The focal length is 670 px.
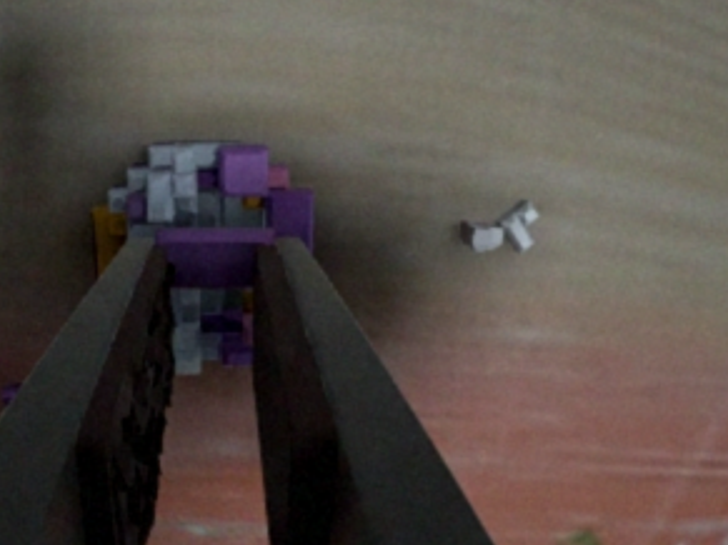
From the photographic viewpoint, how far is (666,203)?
0.148m

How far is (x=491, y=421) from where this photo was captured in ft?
0.504

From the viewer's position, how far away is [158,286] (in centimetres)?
7.4

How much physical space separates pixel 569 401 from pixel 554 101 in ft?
0.229

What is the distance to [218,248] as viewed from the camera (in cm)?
8.8

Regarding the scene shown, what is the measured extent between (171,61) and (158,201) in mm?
32

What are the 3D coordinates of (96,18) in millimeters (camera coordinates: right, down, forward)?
(-47, -50, 114)

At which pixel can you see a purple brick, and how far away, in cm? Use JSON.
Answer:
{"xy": [186, 248], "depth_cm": 8.8}

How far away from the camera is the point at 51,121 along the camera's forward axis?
0.117 metres

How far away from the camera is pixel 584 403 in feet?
0.518

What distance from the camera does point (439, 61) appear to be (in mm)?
129

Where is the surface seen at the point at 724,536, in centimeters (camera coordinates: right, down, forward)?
(12.0, 7.7, 18.5)

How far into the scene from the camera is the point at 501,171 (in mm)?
138

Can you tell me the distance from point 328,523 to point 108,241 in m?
0.090
